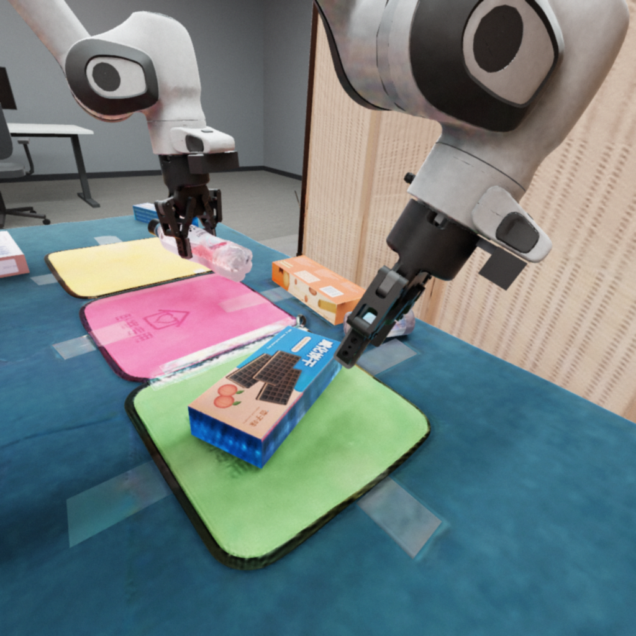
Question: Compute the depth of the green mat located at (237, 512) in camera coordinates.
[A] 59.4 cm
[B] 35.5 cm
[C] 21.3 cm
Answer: B

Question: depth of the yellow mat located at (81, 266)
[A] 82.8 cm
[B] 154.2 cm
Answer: A

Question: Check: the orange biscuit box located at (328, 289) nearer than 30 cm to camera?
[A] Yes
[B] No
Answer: B

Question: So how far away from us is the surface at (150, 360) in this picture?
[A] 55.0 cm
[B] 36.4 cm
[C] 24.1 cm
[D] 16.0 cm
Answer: A

